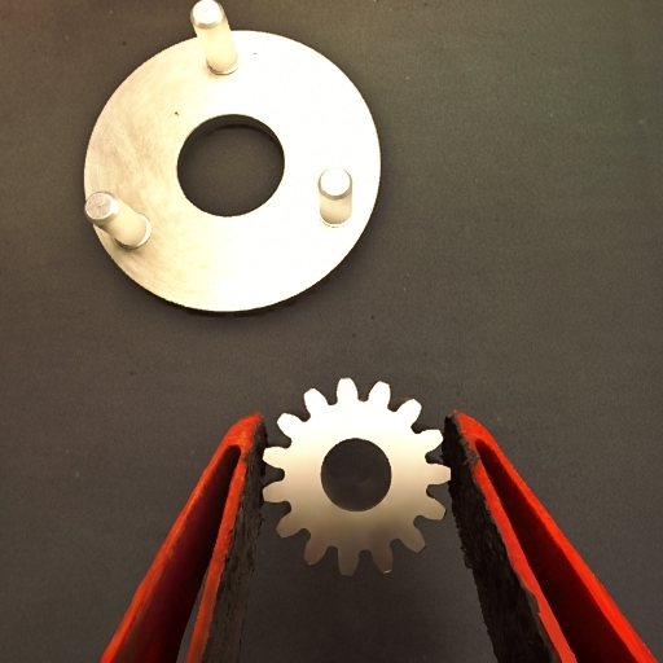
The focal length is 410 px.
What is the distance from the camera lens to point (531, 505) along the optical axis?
0.078 meters

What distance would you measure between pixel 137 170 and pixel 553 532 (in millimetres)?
207

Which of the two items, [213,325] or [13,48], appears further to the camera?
[13,48]

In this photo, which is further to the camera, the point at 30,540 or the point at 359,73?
the point at 359,73

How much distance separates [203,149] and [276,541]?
183 mm

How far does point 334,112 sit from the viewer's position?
0.629 ft

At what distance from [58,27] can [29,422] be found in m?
0.199

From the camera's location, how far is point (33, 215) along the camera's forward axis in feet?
0.652

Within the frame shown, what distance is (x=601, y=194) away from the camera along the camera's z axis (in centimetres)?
19.0

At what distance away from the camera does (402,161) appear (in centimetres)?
19.6

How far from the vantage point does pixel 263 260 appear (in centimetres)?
18.3

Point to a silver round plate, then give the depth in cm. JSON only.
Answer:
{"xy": [311, 115], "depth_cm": 19.2}

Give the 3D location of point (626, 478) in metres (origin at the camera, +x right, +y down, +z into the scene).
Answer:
(0.124, 0.062, 0.174)

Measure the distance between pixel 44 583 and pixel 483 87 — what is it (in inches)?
11.78

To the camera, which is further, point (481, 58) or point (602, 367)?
point (481, 58)

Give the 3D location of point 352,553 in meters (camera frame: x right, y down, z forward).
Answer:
(0.005, 0.047, 0.088)

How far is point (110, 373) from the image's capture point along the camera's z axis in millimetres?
187

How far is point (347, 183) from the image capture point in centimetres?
16.0
